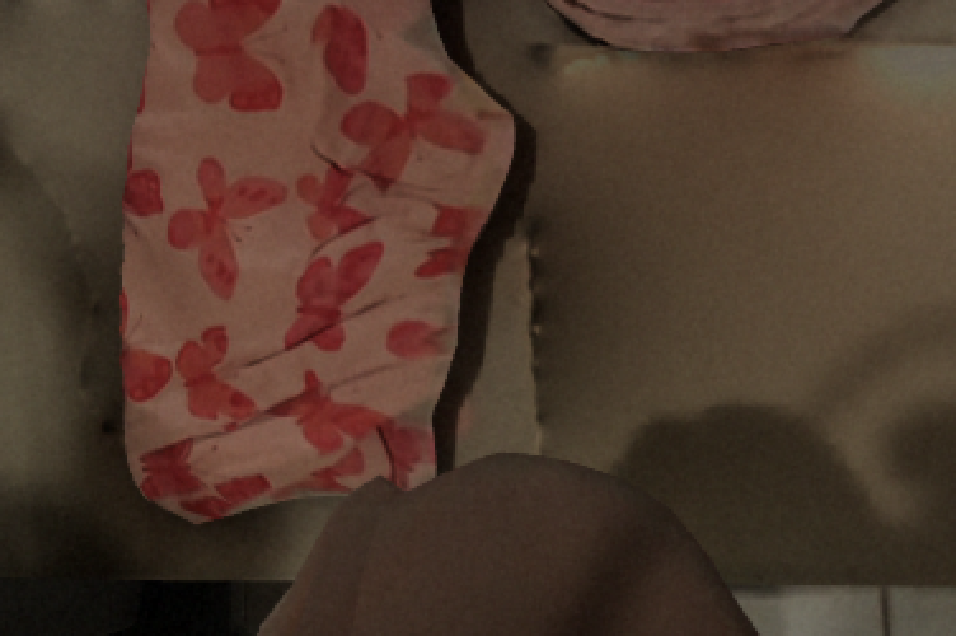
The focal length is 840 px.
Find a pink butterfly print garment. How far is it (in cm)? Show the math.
Pixel: (334, 156)
Opposite edges: (125, 226), (480, 235)
Size in pixels = √((480 - 125)² + (235 - 226)²) = 355 px
True size ≈ 17.4 cm
Distance from the camera = focal length × true size / size in pixels = 840 × 17.4 / 355 = 41.2 cm
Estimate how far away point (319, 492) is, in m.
0.41
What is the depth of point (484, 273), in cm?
42.9
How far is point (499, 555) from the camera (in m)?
0.14
